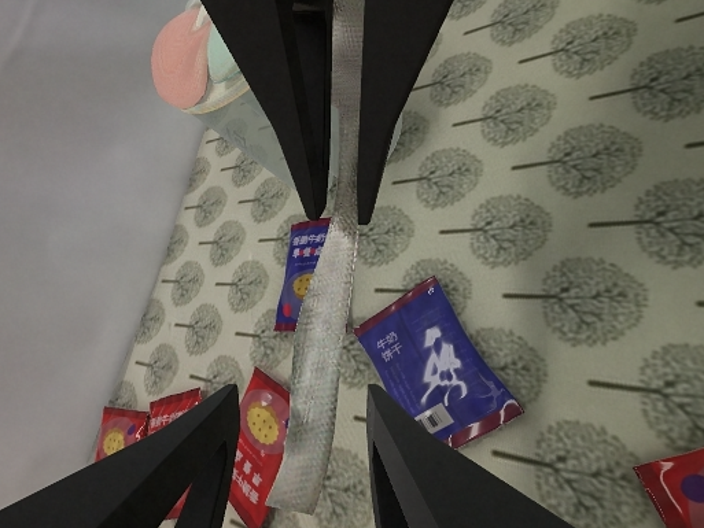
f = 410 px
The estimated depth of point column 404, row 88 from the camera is 9.2 cm.
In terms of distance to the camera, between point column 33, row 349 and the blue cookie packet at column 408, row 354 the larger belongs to point column 33, row 349.
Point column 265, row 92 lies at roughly 9.7 cm from the camera.
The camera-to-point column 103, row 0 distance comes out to 42.6 cm.
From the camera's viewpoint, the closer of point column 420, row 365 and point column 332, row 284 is point column 332, row 284.
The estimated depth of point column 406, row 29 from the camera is 8.2 cm.
